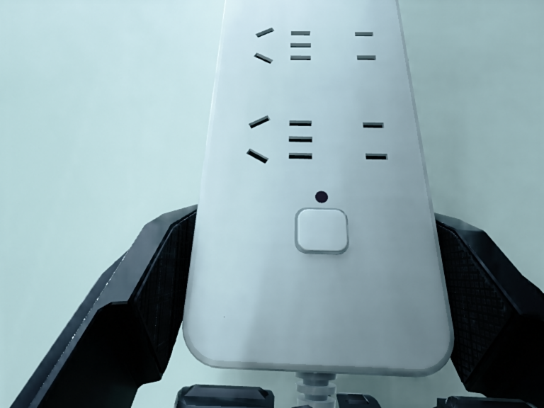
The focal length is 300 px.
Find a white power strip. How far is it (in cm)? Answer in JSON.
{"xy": [302, 106], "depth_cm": 9.9}
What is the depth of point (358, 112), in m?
0.098
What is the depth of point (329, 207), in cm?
8.6
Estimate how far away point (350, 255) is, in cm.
8.1
